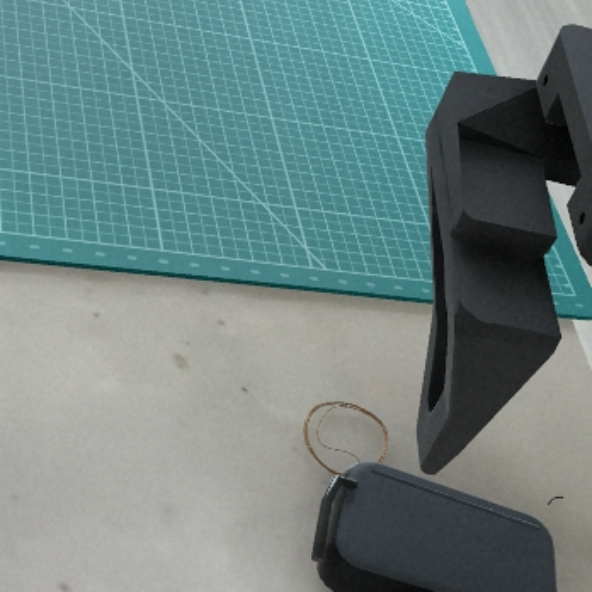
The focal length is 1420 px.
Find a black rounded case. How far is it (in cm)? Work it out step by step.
Pixel: (388, 528)
Opposite edges: (318, 516), (557, 589)
Size in the image = √((557 − 318)² + (589 − 516)²) = 250 px
True size ≈ 6.9 cm
Distance = focal length × true size / size in the image = 1420 × 6.9 / 250 = 39.2 cm
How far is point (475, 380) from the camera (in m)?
0.282
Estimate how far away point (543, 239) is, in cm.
27.8
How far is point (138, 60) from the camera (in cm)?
51.8
